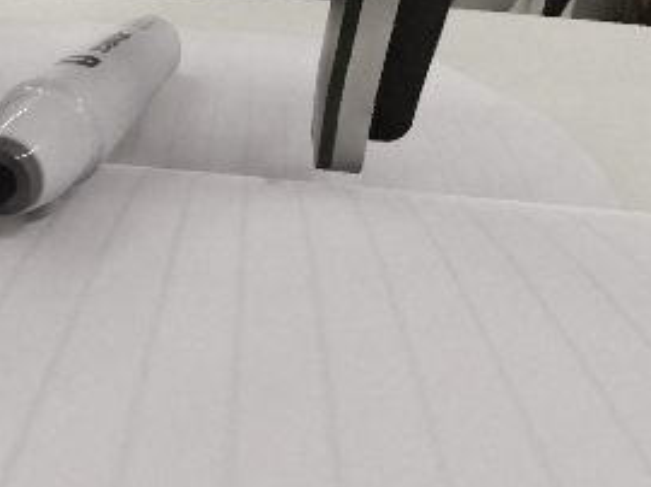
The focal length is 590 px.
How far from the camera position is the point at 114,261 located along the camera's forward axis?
0.205 ft

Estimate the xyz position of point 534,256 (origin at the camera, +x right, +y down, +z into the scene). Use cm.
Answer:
(2.4, 0.2, 8.2)

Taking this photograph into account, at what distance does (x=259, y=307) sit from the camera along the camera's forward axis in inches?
2.39

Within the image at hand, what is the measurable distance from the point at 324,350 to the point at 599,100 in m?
0.229

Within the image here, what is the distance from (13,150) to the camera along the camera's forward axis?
2.25 inches

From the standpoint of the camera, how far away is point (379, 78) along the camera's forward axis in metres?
0.093

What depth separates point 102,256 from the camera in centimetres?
6.3

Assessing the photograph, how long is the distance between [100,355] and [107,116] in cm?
4.1

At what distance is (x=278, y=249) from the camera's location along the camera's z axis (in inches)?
2.82

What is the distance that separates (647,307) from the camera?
0.245 ft

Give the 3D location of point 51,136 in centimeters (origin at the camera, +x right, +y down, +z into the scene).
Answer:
(-3.2, -1.3, 6.3)

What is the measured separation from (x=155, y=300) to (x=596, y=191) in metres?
0.105

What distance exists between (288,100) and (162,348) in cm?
10.6

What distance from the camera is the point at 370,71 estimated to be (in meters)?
0.092
